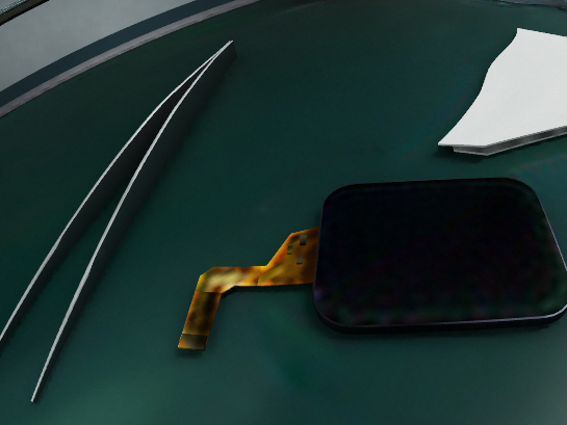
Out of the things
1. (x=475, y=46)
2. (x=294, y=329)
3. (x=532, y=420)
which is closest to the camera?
(x=532, y=420)

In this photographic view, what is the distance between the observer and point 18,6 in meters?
1.464

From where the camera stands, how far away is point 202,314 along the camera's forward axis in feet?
0.234

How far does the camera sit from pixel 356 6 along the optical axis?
196 millimetres

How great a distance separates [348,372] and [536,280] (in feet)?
0.112

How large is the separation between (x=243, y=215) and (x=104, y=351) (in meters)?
0.040

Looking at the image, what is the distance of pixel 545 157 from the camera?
8.7cm

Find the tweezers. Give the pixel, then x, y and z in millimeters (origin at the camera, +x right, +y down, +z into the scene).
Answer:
[157, 145], at (-33, -18, 109)

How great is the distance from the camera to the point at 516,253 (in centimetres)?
6.6

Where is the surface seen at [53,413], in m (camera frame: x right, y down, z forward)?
(-0.041, 0.034, 0.063)

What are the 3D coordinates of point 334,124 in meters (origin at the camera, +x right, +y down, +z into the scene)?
(0.013, -0.023, 0.113)

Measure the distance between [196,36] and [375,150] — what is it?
0.146 meters

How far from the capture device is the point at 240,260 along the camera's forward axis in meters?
0.082

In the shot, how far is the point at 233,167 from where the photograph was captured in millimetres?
107

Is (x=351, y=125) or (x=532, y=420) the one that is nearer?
(x=532, y=420)

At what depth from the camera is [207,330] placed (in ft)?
0.226

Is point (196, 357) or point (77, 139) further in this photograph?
point (77, 139)

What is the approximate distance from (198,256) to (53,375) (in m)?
0.037
